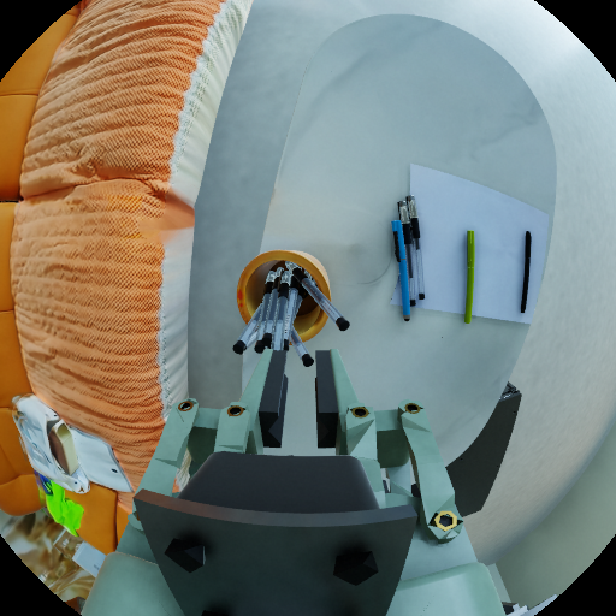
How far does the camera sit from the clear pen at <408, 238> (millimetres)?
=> Somewhere near 335 mm.
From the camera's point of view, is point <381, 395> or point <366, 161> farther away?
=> Probably point <381, 395>.
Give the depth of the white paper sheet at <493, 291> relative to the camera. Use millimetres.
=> Its depth is about 356 mm.
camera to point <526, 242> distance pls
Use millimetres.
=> 326 mm, roughly.
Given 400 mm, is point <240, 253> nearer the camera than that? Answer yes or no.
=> No
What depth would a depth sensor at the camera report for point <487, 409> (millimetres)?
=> It's roughly 412 mm from the lens.
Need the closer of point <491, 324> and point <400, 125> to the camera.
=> Going with point <400, 125>.
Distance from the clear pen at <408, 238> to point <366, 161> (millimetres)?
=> That's roughly 124 mm.
